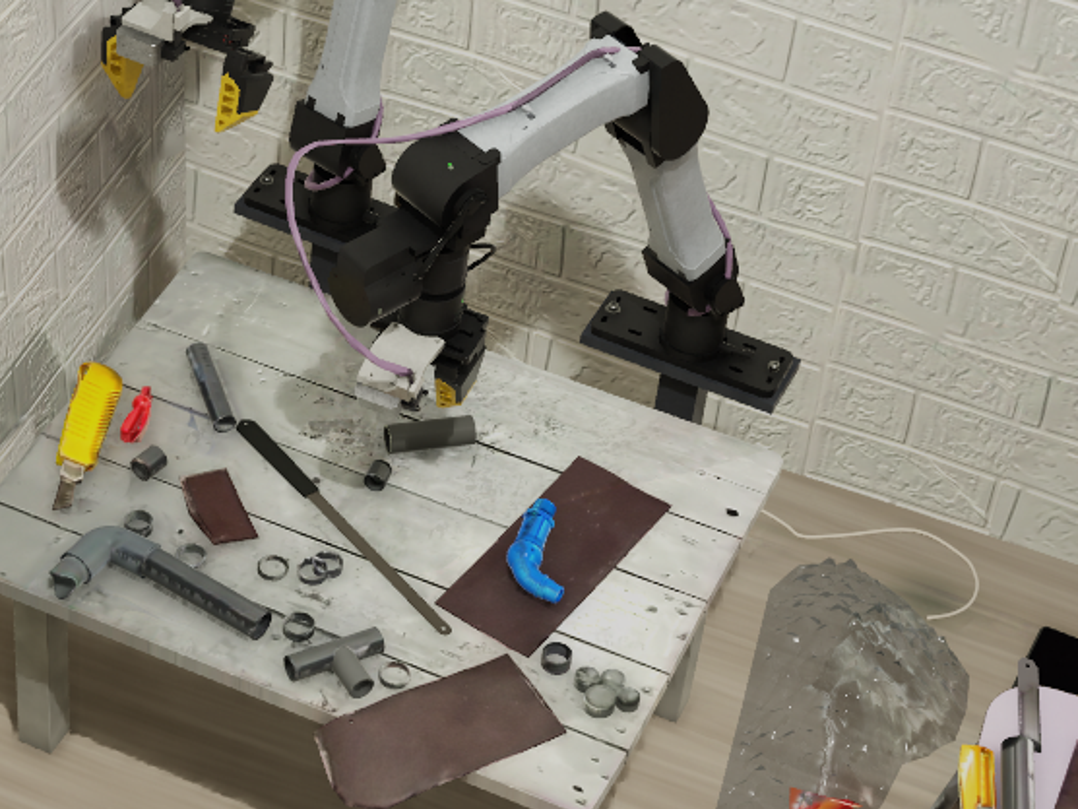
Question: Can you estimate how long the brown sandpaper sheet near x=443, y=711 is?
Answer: 20 centimetres

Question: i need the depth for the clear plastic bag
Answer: 291 centimetres

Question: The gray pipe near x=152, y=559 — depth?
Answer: 255 centimetres

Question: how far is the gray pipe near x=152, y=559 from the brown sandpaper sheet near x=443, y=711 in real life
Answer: 30 centimetres

